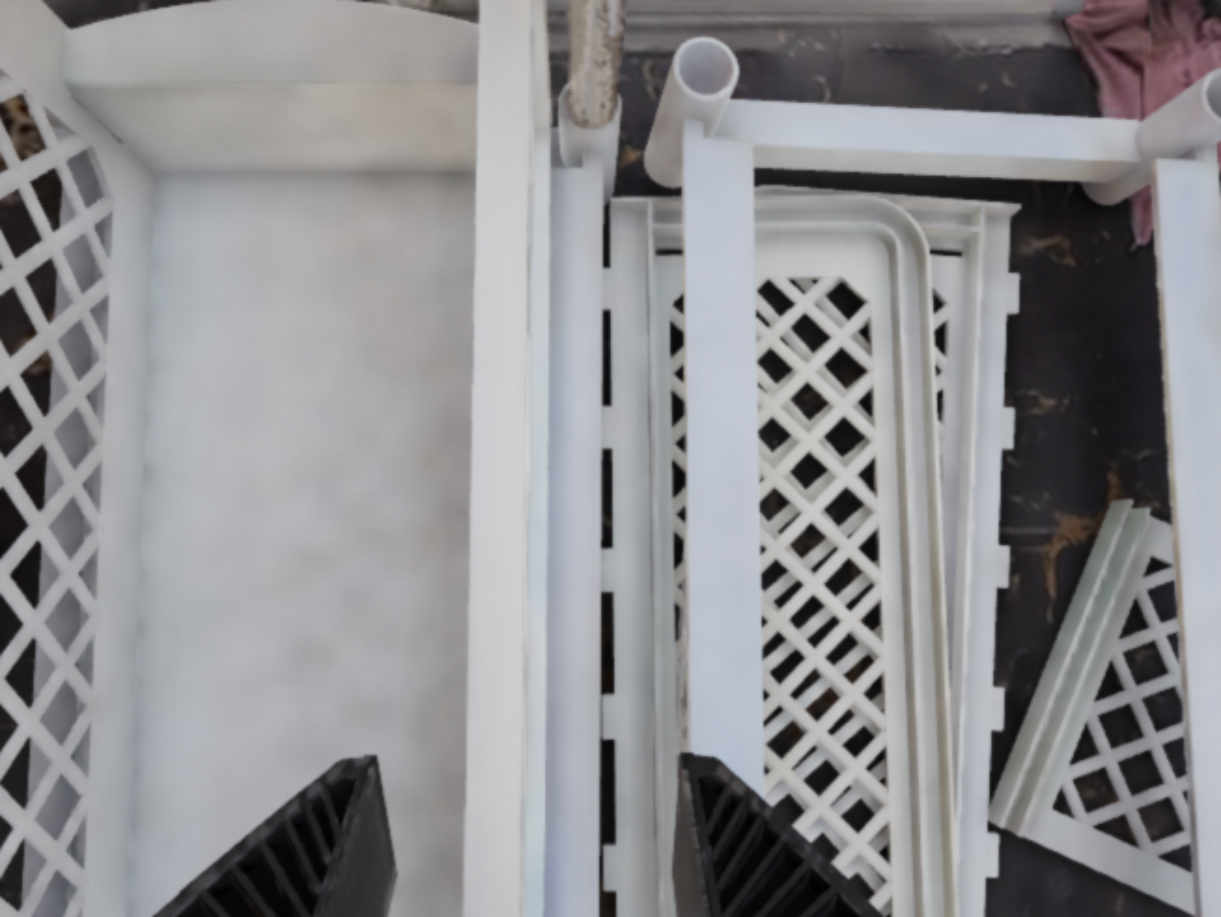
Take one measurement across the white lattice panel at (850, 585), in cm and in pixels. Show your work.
Physical size ≈ 24.0 cm
Endpoints: (833, 196), (862, 856)
Apparent size = √((862 - 833)² + (856 - 196)²) = 661 px
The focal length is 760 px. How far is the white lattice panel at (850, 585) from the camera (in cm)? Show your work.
Depth = focal length · physical size / apparent size = 760 · 24.0 / 661 = 27.6 cm
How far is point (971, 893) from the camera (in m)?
0.272
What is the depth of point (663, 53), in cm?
29.9
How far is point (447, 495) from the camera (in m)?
0.251
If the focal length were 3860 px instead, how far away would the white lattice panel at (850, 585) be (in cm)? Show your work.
Depth = focal length · physical size / apparent size = 3860 · 24.0 / 661 = 140.2 cm
